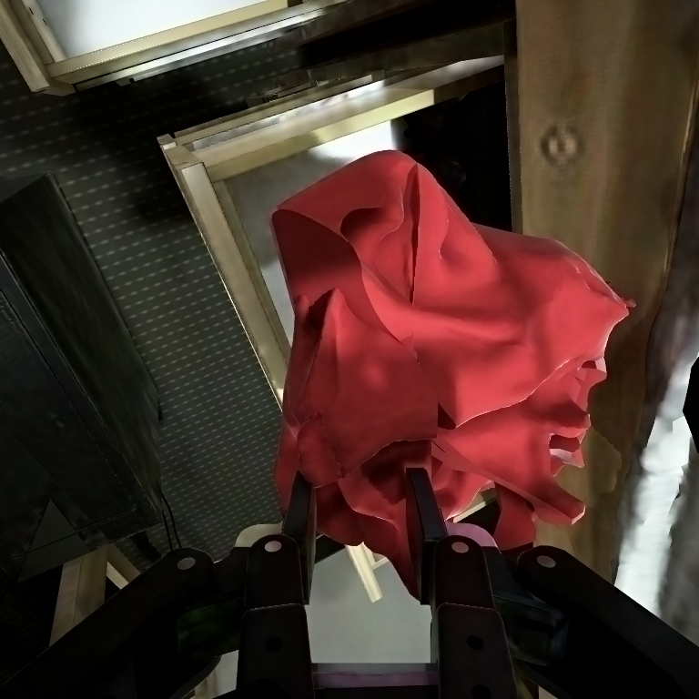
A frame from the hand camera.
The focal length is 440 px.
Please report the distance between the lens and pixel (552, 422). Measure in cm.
17.3 cm

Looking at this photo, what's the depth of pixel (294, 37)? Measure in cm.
76.0 cm

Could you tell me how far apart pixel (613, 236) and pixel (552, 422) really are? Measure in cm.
14.1 cm

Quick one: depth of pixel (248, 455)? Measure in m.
1.365 m

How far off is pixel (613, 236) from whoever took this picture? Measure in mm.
252 mm

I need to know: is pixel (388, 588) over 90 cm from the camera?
Yes

